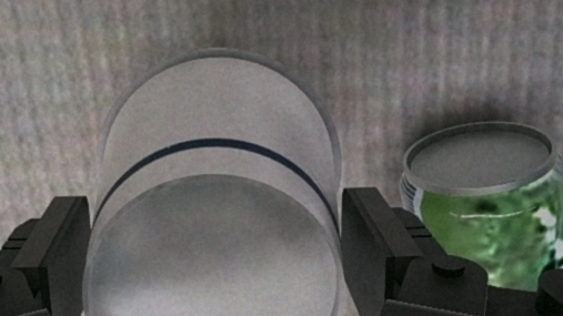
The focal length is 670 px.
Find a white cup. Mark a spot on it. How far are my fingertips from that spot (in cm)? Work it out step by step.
Where the fingertips would meet: pixel (216, 235), depth ~ 15.1 cm
White cup: pixel (263, 176), depth ~ 12.3 cm
Ahead = object depth - fingertip depth = 12.3 - 15.1 = -2.8 cm
Right of the fingertips ~ 0.8 cm
Down from the fingertips ~ -1.6 cm
Distance = sqrt(ahead**2 + right**2 + down**2) = sqrt((-2.8)**2 + 0.8**2 + (-1.6)**2) = 3.3 cm
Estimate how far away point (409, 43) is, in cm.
25.7
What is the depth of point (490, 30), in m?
0.255
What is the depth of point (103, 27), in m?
0.255
